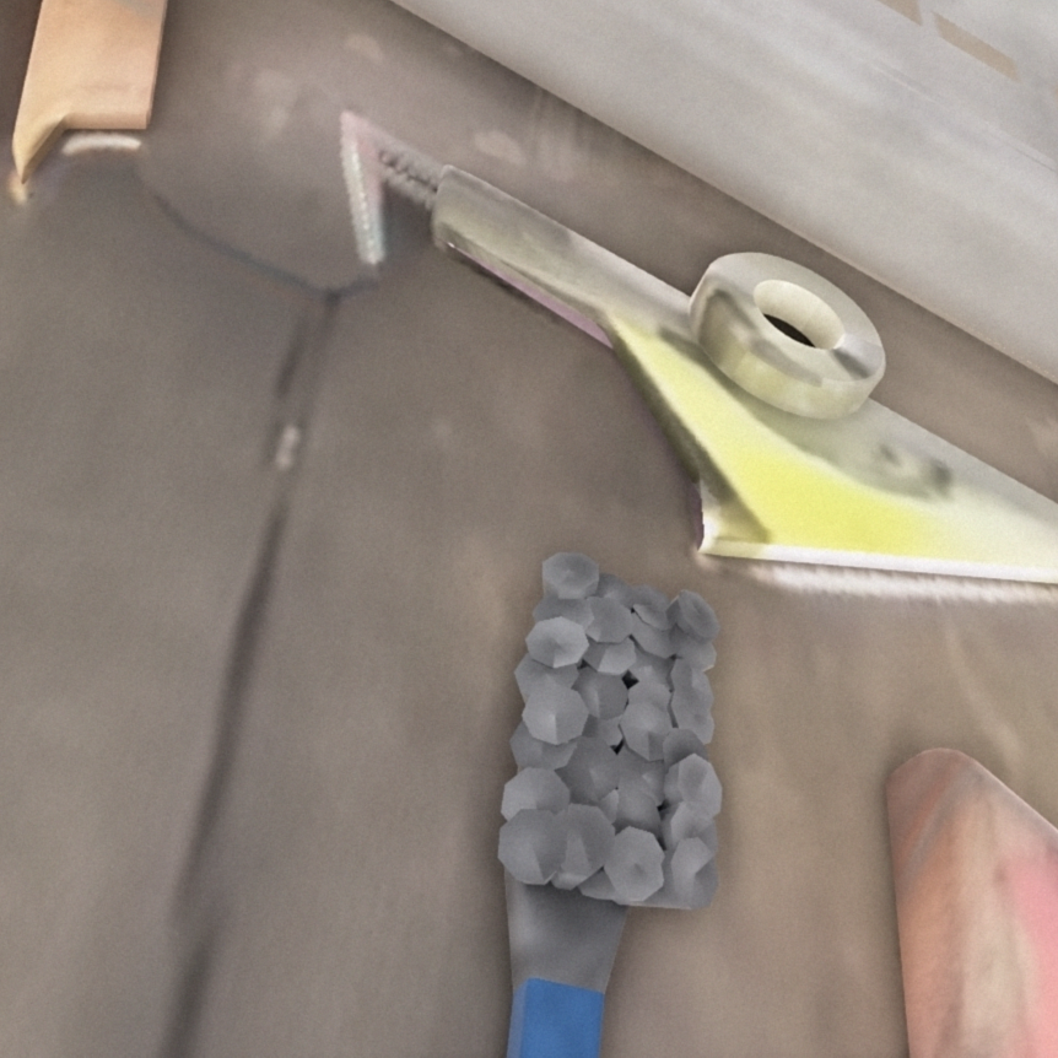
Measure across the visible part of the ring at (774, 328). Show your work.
Actual size ~ 2.7 cm
Edges: (699, 283), (873, 387)
Apparent size = sqrt((873 - 699)**2 + (387 - 283)**2) = 203 px
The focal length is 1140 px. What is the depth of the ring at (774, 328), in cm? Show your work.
Distance = focal length * actual size / apparent size = 1140 * 2.7 / 203 = 15.2 cm
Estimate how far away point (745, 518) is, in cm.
13.4
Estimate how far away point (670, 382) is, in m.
0.145
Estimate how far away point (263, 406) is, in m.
0.122
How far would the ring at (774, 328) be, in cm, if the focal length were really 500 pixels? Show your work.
Distance = focal length * actual size / apparent size = 500 * 2.7 / 203 = 6.7 cm
